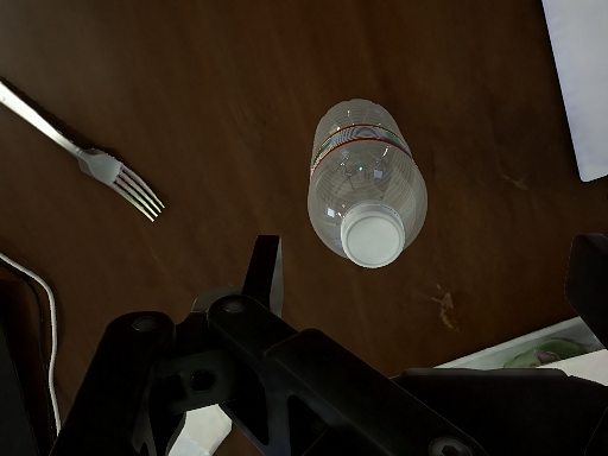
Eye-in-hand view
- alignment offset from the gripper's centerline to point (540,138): 14 centimeters to the right, 3 centimeters down
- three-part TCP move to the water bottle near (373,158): 1 centimeter to the left, 0 centimeters up, 9 centimeters forward
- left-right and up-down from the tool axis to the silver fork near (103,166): 21 centimeters to the left, 6 centimeters down
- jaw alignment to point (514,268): 14 centimeters to the right, 14 centimeters down
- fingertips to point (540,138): 29 centimeters
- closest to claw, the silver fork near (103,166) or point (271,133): Point (271,133)
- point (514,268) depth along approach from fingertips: 25 centimeters
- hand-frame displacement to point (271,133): 7 centimeters to the left, 3 centimeters down, 25 centimeters forward
